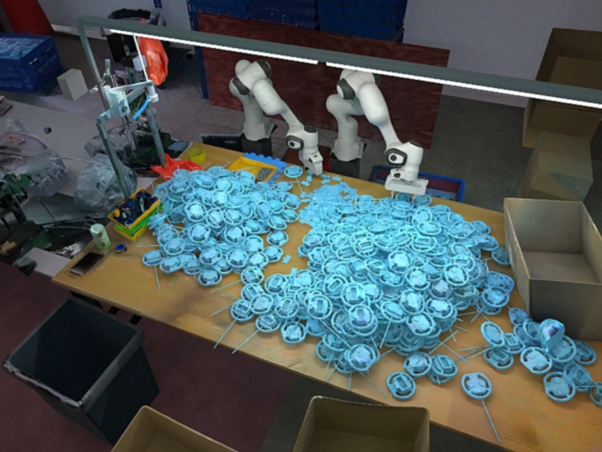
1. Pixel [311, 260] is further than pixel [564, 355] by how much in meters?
Pixel [311, 260] is farther by 0.41 m.
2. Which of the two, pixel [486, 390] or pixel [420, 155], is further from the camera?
Pixel [420, 155] is the farther one.
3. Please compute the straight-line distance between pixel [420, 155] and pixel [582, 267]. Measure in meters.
Close to 0.89 m.
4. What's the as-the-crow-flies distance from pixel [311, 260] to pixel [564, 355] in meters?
I'd say 1.06 m.
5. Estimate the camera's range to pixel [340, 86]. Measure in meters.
That's 2.29 m.
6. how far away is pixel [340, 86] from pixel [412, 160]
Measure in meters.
approx 0.49 m
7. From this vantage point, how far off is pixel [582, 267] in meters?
2.19 m or so.
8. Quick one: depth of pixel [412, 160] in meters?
2.29 m, roughly.
